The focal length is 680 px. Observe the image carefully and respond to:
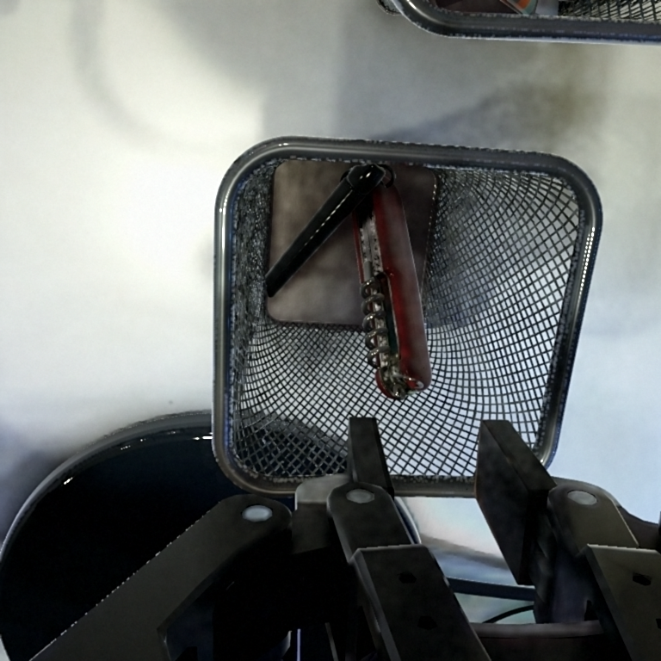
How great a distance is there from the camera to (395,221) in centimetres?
25.1

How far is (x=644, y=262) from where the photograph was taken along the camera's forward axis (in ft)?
0.970

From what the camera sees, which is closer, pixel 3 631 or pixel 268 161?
pixel 268 161

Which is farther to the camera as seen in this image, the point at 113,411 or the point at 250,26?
the point at 113,411

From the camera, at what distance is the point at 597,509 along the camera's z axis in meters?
0.119

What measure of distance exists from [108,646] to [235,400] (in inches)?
4.53

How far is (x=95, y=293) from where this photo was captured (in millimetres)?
277

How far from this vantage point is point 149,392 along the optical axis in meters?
0.293

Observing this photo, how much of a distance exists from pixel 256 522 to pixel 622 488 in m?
0.276

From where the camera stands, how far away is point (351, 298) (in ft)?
0.937

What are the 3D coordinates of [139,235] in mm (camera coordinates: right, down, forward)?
(-76, -38, 270)

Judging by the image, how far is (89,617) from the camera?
89 millimetres

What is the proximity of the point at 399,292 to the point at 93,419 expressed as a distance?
15.1cm

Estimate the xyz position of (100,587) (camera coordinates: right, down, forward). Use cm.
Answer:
(-10.3, 11.5, 30.3)

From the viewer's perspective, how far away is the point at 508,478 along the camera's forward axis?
14.4 centimetres

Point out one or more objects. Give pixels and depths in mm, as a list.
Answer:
- gray pen holder (303,163): 264 mm

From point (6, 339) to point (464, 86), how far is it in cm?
21.2

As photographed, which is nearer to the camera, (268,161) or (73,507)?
(268,161)
